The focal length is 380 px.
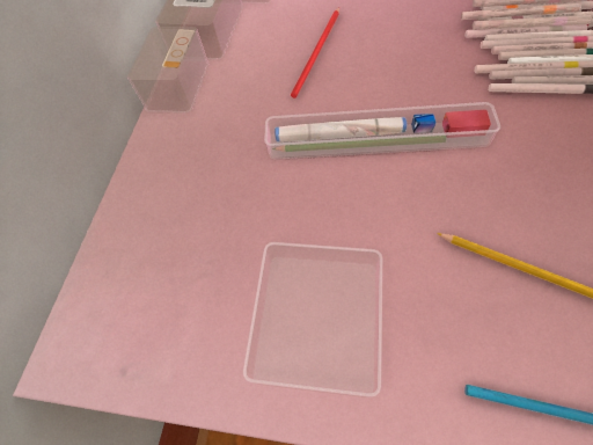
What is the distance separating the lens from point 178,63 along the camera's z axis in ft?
1.31

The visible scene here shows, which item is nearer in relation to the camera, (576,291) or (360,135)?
(576,291)

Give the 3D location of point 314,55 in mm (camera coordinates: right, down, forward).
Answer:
(21, -198, 447)

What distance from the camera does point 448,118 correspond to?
368 millimetres

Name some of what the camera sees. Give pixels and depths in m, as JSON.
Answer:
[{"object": "clear plastic box", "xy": [329, 348], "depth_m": 0.292}, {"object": "slim clear pencil case", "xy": [395, 145], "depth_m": 0.369}]

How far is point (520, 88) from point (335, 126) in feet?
0.66

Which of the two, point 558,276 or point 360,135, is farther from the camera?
point 360,135

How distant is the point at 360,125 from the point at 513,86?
17.2cm

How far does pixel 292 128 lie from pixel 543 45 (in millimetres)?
301

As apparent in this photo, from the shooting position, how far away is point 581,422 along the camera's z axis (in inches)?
9.99

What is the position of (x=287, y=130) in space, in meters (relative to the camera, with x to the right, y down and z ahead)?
(-0.009, -0.092, 0.379)

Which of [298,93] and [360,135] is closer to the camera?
[360,135]

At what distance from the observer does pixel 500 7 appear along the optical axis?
45.8 cm

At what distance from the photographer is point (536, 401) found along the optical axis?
0.26 m

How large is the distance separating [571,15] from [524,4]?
0.05 metres

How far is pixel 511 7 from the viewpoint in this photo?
45.7cm

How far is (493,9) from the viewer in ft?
1.46

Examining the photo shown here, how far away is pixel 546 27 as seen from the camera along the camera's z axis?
0.43 meters
